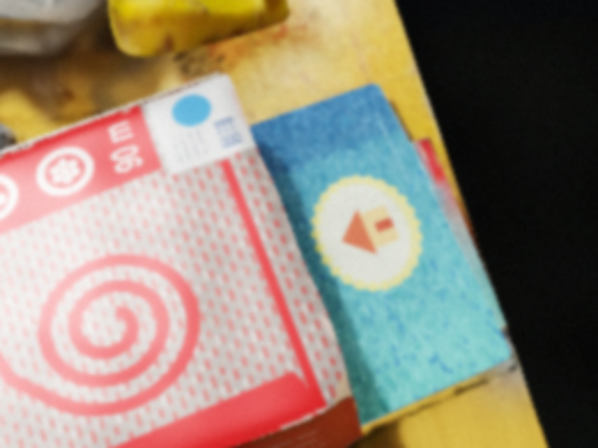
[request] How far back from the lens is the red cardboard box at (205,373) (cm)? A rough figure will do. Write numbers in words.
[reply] seventy-nine centimetres
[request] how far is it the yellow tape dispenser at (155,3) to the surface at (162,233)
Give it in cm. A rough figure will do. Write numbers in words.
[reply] seventeen centimetres
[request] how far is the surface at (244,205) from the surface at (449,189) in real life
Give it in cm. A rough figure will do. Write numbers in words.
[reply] thirteen centimetres
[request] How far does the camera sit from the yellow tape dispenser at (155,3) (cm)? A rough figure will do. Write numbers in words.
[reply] ninety-four centimetres
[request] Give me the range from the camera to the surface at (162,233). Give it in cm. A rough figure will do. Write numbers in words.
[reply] eighty-four centimetres
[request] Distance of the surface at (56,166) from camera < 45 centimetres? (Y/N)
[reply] N
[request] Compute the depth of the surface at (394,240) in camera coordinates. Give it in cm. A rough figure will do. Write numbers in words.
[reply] eighty-eight centimetres
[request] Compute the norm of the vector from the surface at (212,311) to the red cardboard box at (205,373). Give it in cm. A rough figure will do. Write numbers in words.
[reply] four centimetres
